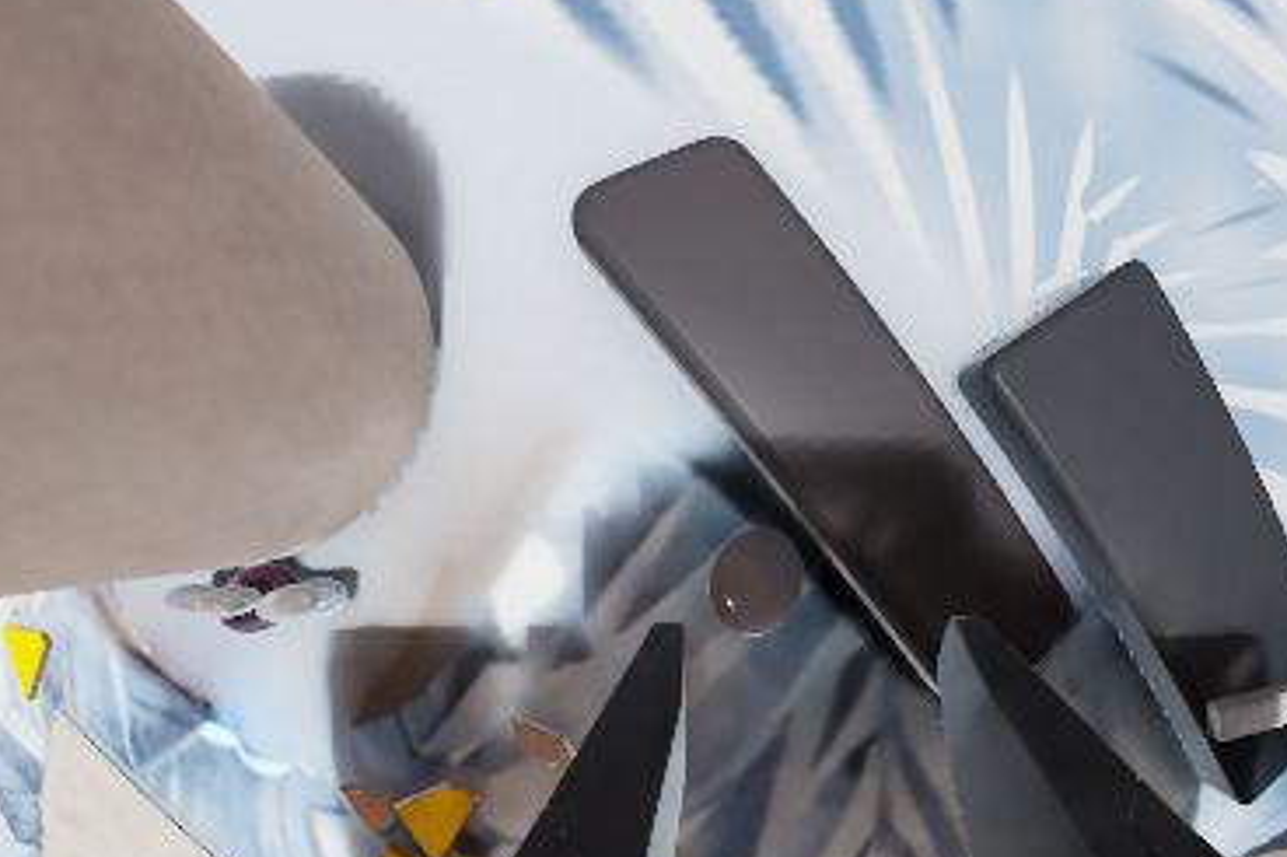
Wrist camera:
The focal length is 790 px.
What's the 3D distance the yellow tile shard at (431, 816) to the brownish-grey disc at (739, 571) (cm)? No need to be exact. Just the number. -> 9
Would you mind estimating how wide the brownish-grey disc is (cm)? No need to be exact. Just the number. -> 2
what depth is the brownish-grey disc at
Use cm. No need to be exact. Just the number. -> 15
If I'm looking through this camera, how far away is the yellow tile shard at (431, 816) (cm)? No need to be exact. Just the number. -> 16
